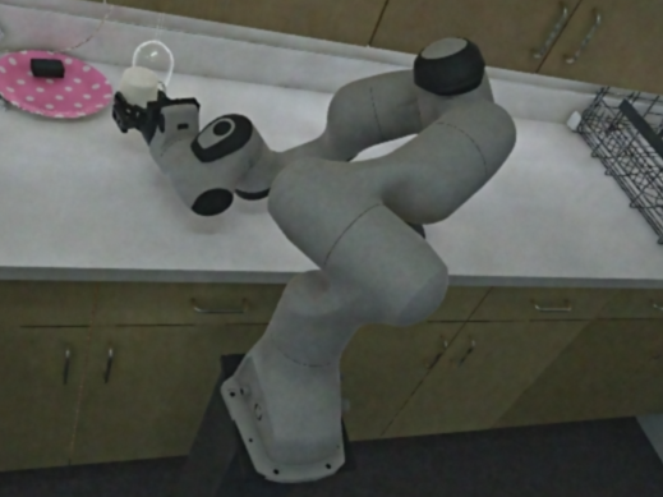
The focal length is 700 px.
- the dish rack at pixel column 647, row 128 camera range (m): 1.79
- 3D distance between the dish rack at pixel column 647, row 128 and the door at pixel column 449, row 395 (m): 0.86
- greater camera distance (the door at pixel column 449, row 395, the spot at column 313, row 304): door at pixel column 449, row 395
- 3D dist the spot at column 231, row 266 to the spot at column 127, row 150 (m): 0.34
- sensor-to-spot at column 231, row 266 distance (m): 1.22
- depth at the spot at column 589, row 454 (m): 2.37
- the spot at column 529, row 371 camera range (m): 1.91
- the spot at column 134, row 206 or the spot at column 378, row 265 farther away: spot at column 134, row 206
